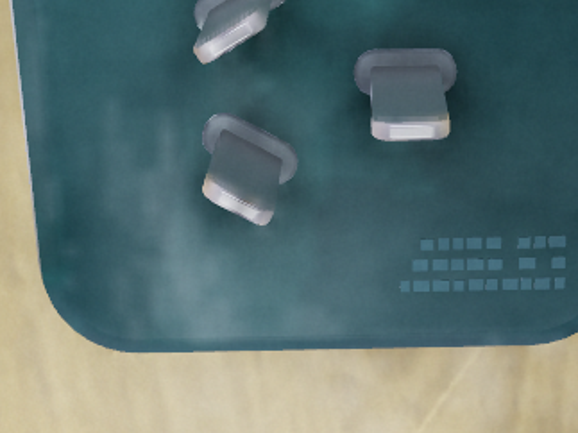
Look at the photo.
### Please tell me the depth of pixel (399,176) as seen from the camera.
15 centimeters

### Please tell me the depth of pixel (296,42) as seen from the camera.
14 centimeters

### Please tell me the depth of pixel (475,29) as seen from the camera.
14 centimeters

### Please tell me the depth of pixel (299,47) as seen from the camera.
14 centimeters

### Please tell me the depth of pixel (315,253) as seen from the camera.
15 centimeters

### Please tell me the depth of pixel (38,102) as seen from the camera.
15 centimeters

